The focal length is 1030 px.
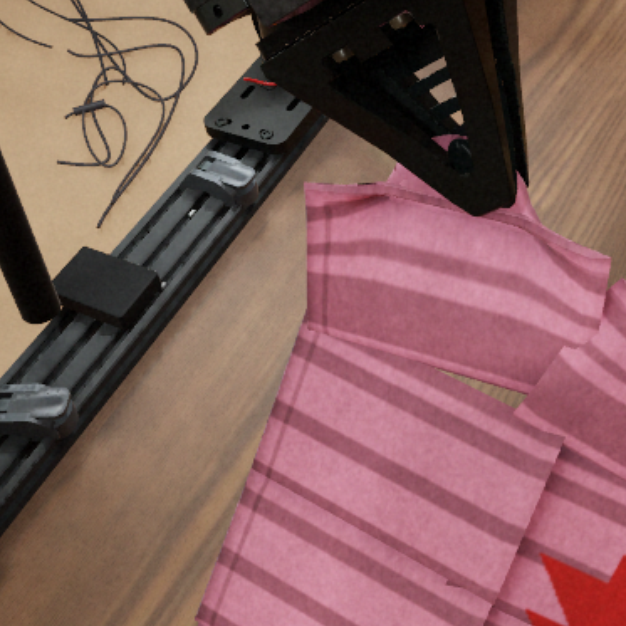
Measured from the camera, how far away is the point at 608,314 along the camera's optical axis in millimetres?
314

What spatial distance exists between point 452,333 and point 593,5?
0.595 meters

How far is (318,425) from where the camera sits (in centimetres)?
37.8

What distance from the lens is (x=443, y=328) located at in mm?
343

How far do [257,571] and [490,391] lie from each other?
0.253m

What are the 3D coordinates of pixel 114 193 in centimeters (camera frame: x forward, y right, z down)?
(187.9, -35.4, -21.6)

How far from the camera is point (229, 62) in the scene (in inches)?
82.93

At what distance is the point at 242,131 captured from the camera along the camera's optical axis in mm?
743

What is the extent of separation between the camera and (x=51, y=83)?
2137 millimetres

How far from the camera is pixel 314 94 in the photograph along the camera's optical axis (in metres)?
0.300

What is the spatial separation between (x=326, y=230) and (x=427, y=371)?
6.0 cm

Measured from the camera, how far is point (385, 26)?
0.925ft

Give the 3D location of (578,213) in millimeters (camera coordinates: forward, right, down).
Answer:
(694, 183, -68)

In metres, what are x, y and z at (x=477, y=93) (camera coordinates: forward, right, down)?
(0.286, 0.047, -0.063)

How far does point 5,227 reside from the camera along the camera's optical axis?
23.49 inches
